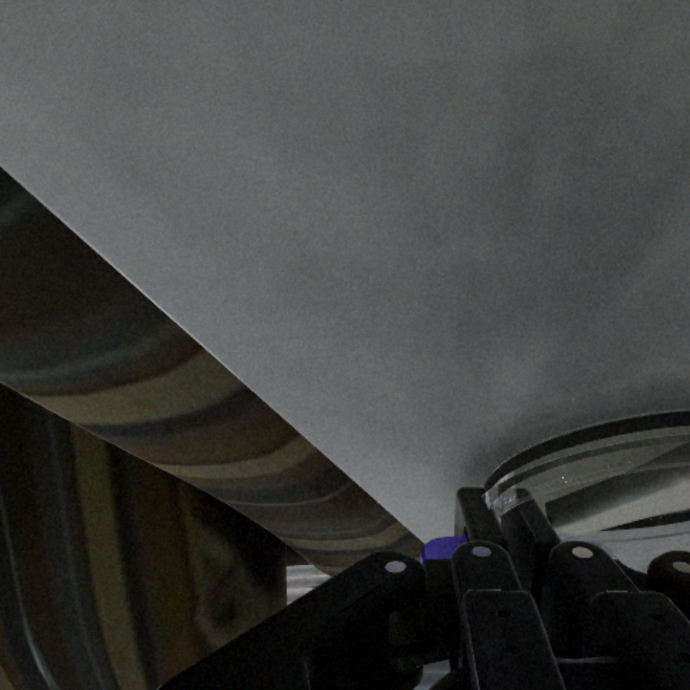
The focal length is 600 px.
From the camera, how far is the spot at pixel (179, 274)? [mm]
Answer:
Estimated at 103mm.
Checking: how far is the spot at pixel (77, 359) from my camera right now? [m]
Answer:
Roughly 0.214m from the viewpoint.
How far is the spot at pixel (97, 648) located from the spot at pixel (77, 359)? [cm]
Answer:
I get 26.8cm.
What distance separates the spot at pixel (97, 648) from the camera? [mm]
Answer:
378mm from the camera.
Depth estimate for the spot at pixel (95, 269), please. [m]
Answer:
About 0.186m from the camera.
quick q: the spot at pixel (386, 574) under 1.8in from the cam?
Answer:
Nope
